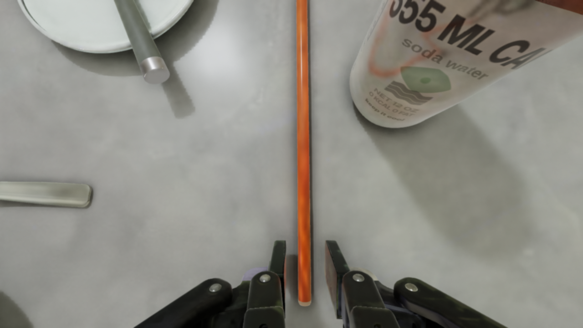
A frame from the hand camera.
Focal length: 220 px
Tell me the end-effector-frame translation to the spoon at (142, 52).
[A] 10 centimeters right, 12 centimeters down, 1 centimeter forward [B] 10 centimeters left, 12 centimeters down, 1 centimeter forward [C] 10 centimeters right, 12 centimeters up, 1 centimeter forward [D] 10 centimeters left, 12 centimeters up, 1 centimeter forward
D
Still short of the utensil at (28, 192) after the jaws advance 4 centimeters straight ahead?
[A] No [B] Yes
A
What's the sideways correction so the jaws line up with the utensil at (28, 192)?
[A] 19 centimeters right [B] 19 centimeters left
B
what's the in-plane offset to pixel (13, 135) from the tool tip's line
[A] 21 centimeters right, 7 centimeters up [B] 21 centimeters left, 7 centimeters up [C] 21 centimeters right, 7 centimeters down [D] 21 centimeters left, 7 centimeters down
B
If the end effector wanted to touch pixel (17, 2), how should it shift along each of its own axes?
[A] 22 centimeters left, 18 centimeters down, 5 centimeters forward [B] 22 centimeters right, 18 centimeters down, 5 centimeters forward [C] 22 centimeters right, 18 centimeters up, 5 centimeters forward [D] 22 centimeters left, 18 centimeters up, 5 centimeters forward
D
Is pixel (295, 148) beyond where the jaws end up after a 6 centimeters advance along their pointing direction?
[A] No [B] Yes
A
in my own camera frame should I move up or down so I'm pointing straight at the utensil at (28, 192)
[A] up [B] down
A
